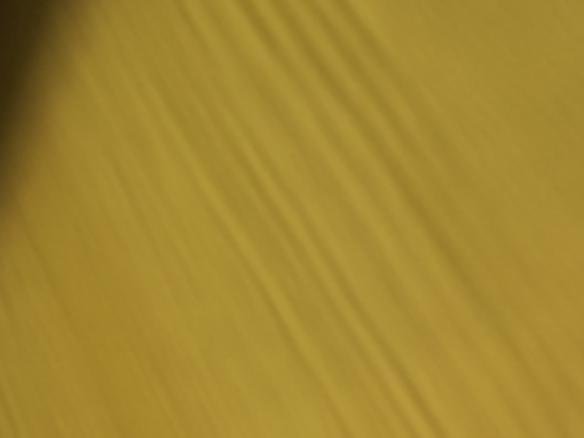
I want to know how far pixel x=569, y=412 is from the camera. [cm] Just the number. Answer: 24.9
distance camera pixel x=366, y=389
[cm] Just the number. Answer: 28.9
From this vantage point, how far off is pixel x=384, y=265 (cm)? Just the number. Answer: 28.4
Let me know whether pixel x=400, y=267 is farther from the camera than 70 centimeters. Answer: no
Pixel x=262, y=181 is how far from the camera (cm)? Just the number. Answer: 31.4
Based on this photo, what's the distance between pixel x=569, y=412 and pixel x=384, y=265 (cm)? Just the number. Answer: 4.8
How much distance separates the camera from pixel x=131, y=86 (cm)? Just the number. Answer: 35.4
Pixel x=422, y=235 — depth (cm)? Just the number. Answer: 27.6
